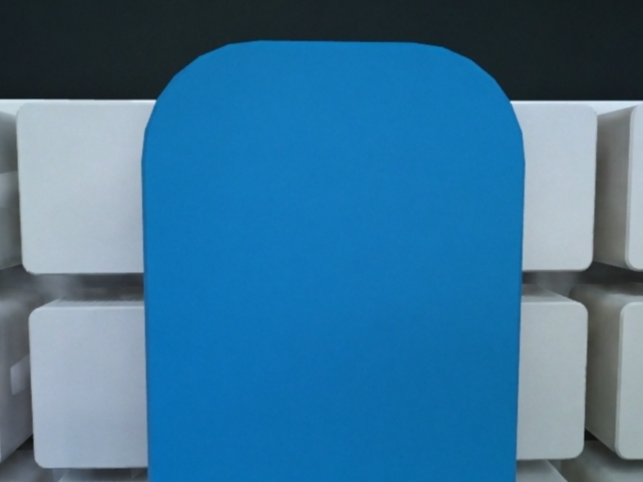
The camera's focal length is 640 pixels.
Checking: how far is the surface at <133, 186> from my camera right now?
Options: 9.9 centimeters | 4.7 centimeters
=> 9.9 centimeters
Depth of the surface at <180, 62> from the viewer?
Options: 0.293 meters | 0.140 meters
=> 0.140 meters
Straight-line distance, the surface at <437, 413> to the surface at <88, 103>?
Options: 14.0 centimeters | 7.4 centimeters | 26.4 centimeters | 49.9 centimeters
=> 7.4 centimeters
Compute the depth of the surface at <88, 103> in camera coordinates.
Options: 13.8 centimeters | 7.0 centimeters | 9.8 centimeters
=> 9.8 centimeters
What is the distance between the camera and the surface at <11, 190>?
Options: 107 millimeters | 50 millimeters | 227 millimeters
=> 107 millimeters
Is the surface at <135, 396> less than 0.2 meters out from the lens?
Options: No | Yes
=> Yes
